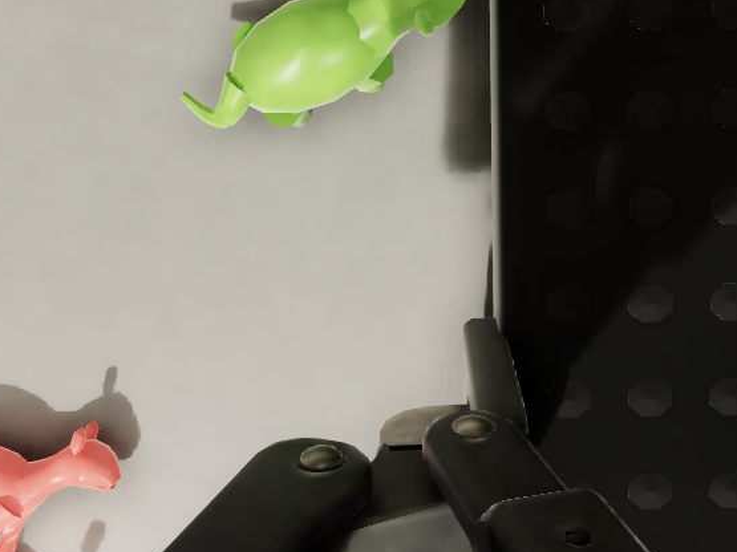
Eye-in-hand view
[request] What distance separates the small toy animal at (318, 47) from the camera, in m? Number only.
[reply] 0.15
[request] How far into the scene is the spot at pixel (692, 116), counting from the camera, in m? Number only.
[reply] 0.15
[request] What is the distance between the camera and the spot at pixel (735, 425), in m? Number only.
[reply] 0.15
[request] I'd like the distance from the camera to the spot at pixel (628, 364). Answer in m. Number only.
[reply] 0.15
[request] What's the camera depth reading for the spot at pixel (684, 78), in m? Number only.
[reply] 0.15
